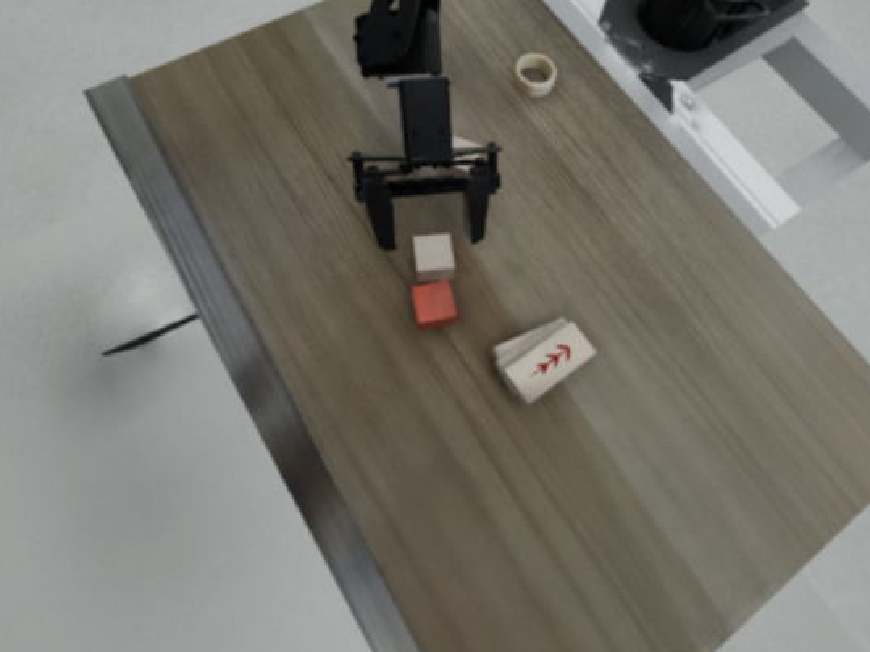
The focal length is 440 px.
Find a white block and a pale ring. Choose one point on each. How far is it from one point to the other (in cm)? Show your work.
White block: at (573, 347), depth: about 30.6 cm
Pale ring: at (539, 62), depth: about 43.3 cm
Gap across the image: about 25.9 cm
Depth gap = 43.3 - 30.6 = 12.7 cm
Straight-line distance = sqrt(gap across the image^2 + depth gap^2) = sqrt(25.9^2 + 12.7^2) = 28.8 cm
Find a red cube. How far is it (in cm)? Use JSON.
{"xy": [438, 315], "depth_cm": 32.2}
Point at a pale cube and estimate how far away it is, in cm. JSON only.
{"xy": [439, 262], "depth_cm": 33.5}
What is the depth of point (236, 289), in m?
0.346
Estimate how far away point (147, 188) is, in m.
0.364
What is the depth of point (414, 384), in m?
0.332
